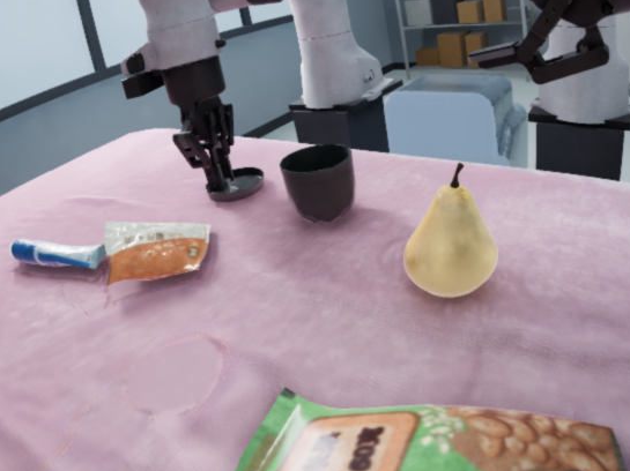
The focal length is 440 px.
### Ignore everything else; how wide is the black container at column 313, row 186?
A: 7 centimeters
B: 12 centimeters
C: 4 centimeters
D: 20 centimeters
A

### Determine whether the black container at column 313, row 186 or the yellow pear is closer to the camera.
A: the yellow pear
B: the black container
A

